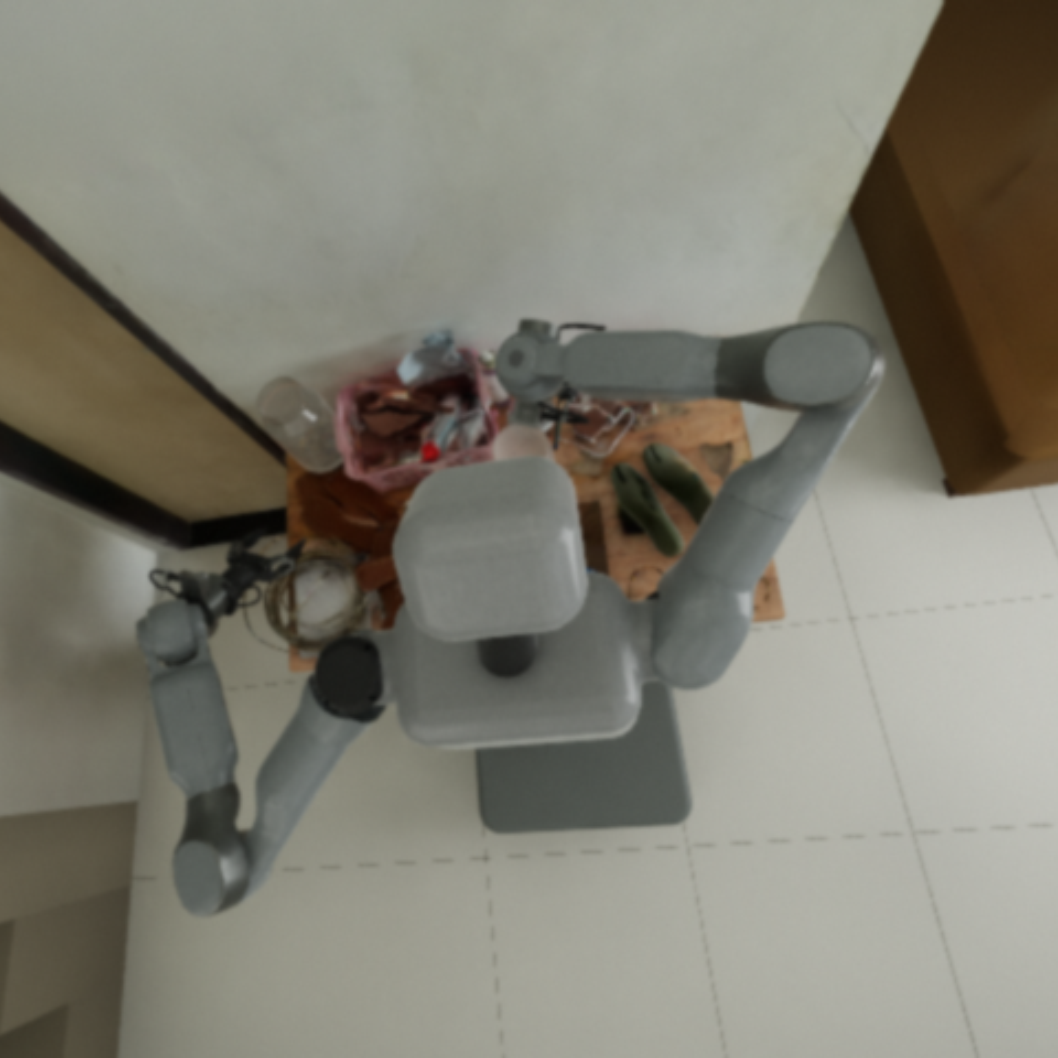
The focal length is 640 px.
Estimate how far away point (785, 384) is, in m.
0.657
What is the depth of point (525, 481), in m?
0.506
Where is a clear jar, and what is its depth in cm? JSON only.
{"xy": [298, 415], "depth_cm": 141.6}
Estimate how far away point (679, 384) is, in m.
0.733
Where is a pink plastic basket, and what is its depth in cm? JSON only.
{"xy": [391, 380], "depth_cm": 150.6}
